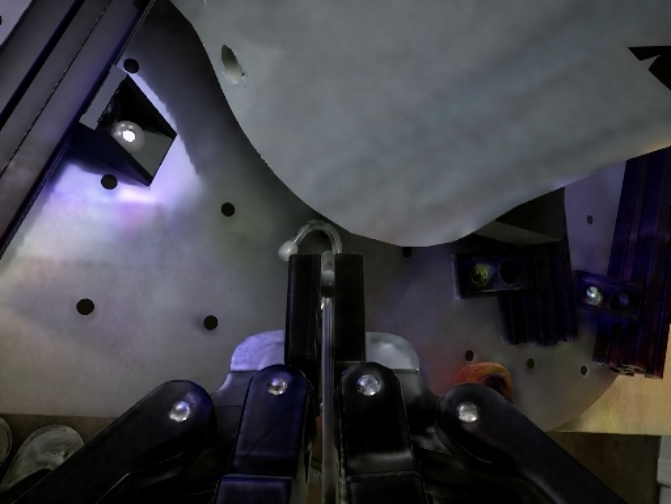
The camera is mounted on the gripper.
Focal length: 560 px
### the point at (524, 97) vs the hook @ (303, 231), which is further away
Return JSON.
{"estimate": "hook @ (303, 231)"}

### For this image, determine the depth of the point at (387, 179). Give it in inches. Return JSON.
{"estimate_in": 6.0}

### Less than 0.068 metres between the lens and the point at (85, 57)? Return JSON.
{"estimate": false}

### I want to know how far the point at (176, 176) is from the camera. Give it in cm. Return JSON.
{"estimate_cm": 19.1}

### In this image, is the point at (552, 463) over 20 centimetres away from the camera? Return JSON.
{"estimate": false}

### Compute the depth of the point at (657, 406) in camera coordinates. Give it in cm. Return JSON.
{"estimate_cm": 33.3}

